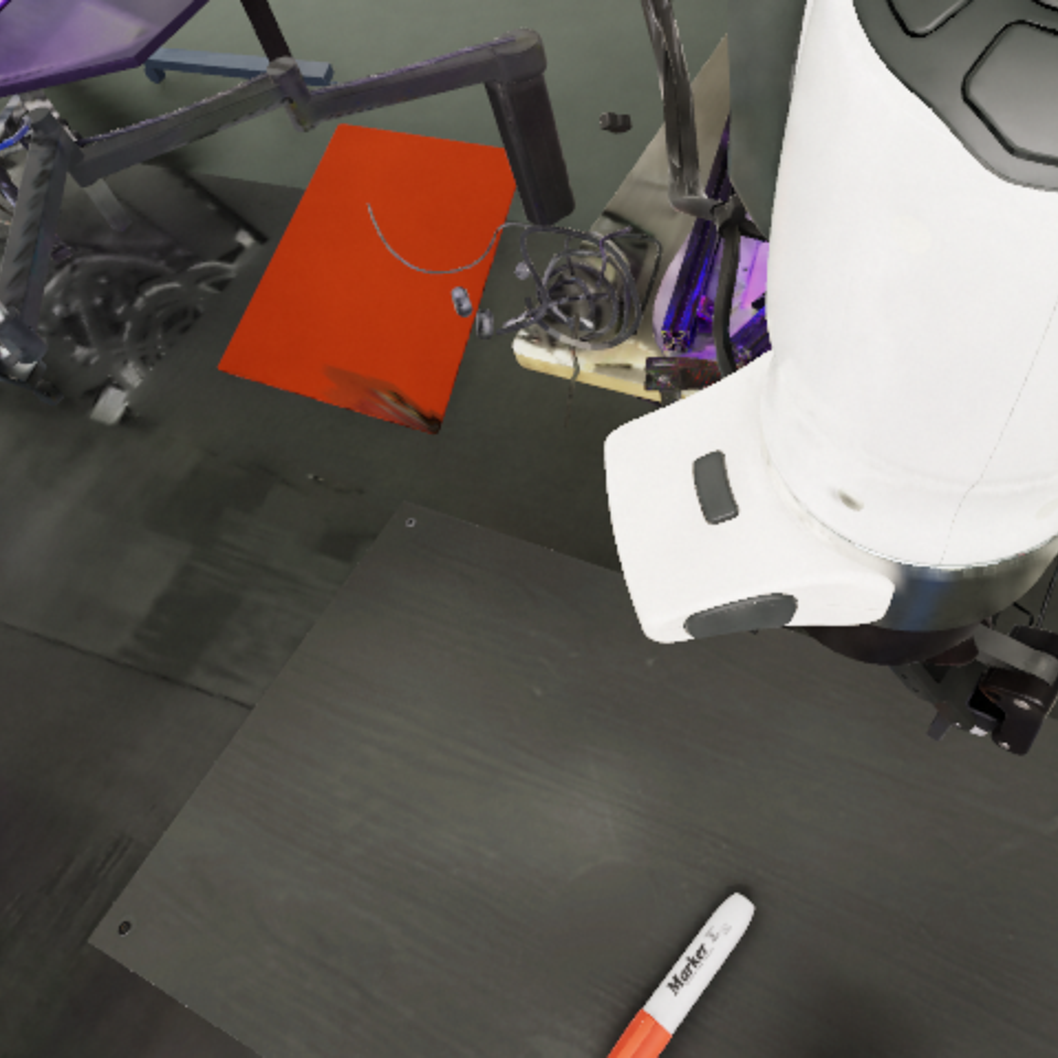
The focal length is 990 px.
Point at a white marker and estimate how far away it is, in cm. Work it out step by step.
Pixel: (693, 975)
Endpoints: (658, 1020), (744, 898)
Size in pixels = sqrt((744 - 658)**2 + (1020 - 898)**2) = 149 px
Physical size ~ 8.3 cm
Distance = focal length * physical size / size in pixels = 990 * 8.3 / 149 = 55.1 cm
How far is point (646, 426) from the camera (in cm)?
28.8
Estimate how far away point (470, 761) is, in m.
0.687
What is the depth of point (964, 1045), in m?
0.538
